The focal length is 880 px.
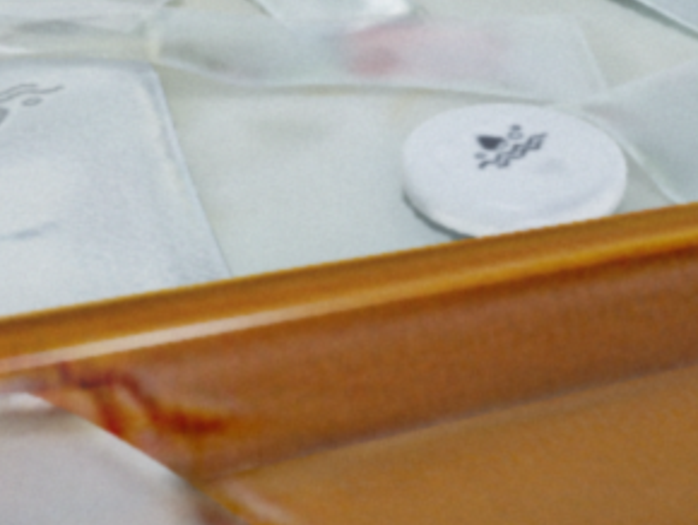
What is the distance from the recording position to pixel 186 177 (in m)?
0.159

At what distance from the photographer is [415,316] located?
101mm

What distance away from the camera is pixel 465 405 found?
110 millimetres

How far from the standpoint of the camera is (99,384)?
0.316 feet

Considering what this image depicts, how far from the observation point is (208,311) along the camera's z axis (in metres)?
0.098

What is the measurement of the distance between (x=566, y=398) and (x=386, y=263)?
0.032m

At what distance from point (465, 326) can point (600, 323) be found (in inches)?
0.74

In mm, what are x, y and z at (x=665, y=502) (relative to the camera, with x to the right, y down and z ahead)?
(37, 28, 99)

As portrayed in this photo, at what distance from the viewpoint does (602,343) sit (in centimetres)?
11.1

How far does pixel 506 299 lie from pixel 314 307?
0.075 ft

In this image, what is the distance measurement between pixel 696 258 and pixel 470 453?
1.48 inches

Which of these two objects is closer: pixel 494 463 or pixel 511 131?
pixel 494 463

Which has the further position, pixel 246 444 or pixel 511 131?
pixel 511 131

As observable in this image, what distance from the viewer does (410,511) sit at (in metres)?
0.101

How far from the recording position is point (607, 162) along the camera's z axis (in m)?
0.153

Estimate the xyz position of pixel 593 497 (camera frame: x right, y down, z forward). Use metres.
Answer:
(0.029, 0.027, 0.101)
